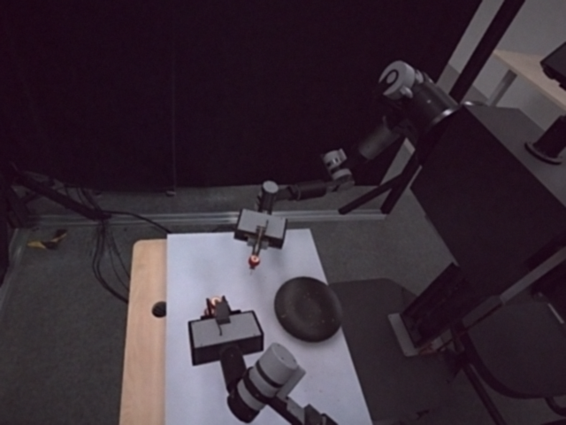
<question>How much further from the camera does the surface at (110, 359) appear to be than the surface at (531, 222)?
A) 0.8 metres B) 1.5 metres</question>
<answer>A</answer>
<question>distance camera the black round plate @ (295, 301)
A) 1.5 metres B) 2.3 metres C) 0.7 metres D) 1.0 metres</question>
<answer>D</answer>
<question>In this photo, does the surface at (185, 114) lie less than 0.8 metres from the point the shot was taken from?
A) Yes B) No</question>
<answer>B</answer>
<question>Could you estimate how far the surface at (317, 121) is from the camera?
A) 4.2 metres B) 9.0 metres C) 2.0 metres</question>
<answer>C</answer>
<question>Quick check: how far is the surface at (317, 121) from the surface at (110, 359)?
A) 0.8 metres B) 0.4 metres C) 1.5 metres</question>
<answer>C</answer>
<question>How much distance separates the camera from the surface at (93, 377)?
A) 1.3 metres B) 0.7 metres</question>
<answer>A</answer>
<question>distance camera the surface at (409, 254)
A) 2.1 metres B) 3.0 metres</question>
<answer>A</answer>
